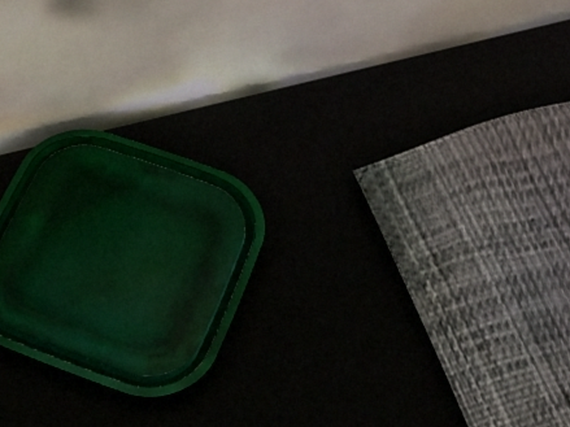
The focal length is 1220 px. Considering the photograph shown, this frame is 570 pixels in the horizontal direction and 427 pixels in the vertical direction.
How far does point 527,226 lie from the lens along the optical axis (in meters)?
0.428

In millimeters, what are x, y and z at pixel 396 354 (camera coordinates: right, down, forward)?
(36, 46, 407)

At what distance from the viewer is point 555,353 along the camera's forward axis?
408mm

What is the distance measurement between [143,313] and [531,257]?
0.432ft

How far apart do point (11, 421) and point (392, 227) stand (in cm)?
14.4

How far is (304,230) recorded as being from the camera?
1.403 ft

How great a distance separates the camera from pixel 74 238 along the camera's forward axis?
414mm

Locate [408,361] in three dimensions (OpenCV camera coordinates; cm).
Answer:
(4.0, 4.8, 40.6)

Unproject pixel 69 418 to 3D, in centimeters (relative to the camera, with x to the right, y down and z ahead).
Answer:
(-6.8, 6.5, 38.5)

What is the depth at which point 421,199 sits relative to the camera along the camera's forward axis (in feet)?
1.415

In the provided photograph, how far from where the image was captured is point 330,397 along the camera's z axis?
1.302ft

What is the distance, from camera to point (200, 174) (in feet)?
1.414

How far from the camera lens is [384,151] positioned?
447 mm

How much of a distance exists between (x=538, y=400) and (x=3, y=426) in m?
0.169

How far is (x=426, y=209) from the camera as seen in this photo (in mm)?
429

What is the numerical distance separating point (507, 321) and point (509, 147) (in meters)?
0.066
